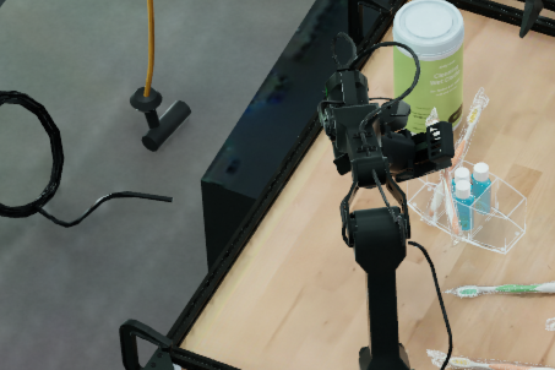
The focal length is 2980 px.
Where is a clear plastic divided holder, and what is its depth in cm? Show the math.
Location: (501, 218)
Endpoints: (470, 242), (514, 187)
Apparent size = √((514 - 470)² + (242 - 187)²) = 70 px
Real size ≈ 10.7 cm
Distance = focal length × real size / apparent size = 2980 × 10.7 / 70 = 455.5 cm
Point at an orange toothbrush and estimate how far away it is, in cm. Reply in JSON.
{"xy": [475, 112], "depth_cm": 445.3}
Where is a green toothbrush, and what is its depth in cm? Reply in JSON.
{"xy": [463, 289], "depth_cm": 438.3}
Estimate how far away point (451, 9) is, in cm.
453.2
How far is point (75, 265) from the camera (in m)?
5.613
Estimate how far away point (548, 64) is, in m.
4.733
